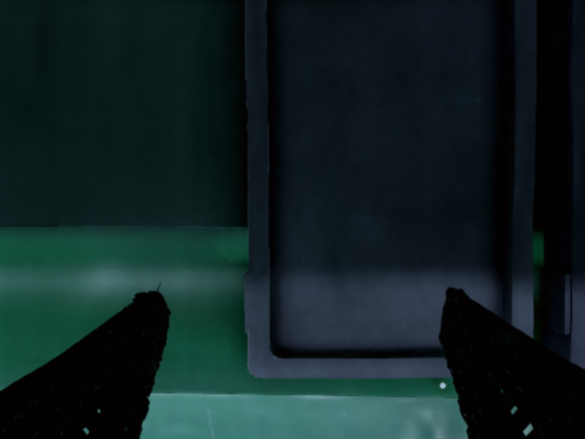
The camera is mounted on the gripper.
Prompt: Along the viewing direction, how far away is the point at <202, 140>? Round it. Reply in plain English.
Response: About 20 cm from the camera.

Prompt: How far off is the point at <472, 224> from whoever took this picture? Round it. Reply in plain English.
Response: The camera is 18 cm from the point at <472, 224>.

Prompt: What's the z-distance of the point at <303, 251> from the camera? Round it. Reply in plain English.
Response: Estimated at 19 cm.

